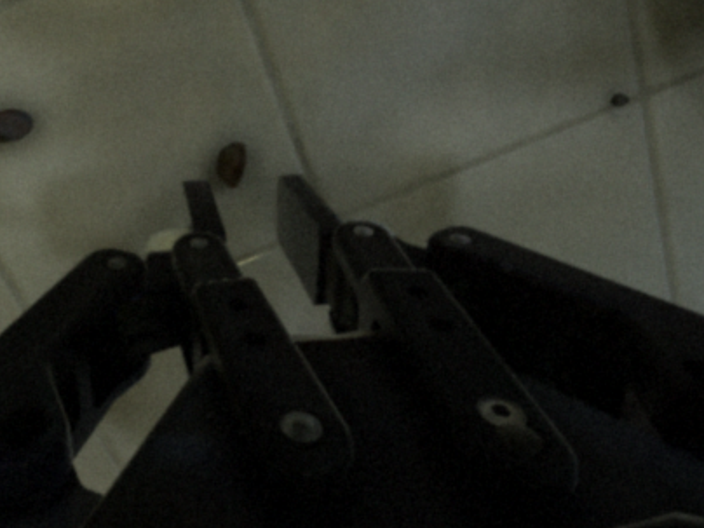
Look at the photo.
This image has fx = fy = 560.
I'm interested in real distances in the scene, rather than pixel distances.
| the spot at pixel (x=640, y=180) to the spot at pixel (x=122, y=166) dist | 0.181 m |
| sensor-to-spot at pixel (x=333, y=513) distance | 0.076 m |
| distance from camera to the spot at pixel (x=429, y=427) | 0.090 m |
